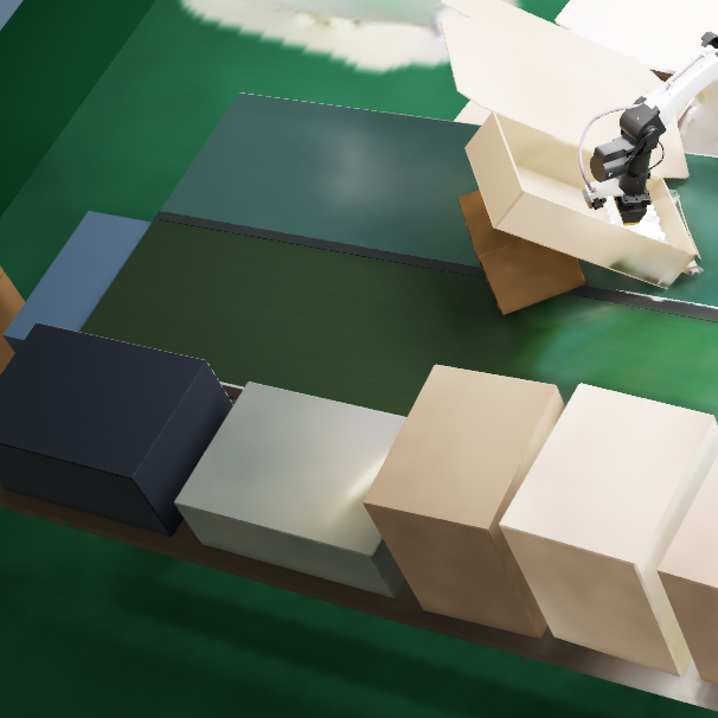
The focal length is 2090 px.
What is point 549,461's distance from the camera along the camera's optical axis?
384.7cm

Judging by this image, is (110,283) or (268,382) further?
(110,283)

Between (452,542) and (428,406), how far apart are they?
0.286 m

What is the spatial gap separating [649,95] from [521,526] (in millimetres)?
1020

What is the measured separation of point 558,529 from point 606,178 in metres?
0.867

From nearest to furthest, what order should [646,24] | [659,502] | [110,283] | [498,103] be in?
[659,502], [498,103], [110,283], [646,24]

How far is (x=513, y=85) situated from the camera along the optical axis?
4.531 metres

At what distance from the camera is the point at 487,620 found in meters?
4.117

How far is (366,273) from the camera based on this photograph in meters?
4.873

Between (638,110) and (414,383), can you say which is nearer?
(638,110)

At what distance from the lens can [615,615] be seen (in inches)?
151.50

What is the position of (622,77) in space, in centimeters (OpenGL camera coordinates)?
(60.5, 64.6, -481.2)

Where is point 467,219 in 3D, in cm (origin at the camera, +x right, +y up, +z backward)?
(23.8, 30.5, -458.7)

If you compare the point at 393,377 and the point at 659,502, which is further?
the point at 393,377

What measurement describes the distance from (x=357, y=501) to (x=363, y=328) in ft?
2.075

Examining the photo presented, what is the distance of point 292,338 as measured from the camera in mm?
4820

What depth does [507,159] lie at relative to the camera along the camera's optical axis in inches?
170.36

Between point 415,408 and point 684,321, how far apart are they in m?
0.739

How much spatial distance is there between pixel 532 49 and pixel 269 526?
48.85 inches

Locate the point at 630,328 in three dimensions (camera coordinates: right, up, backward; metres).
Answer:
(0.585, 0.065, -4.501)

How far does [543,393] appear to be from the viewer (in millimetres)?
3964

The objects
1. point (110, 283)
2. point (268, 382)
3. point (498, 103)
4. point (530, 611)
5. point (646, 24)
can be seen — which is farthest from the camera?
point (646, 24)

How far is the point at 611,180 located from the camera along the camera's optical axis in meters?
4.381
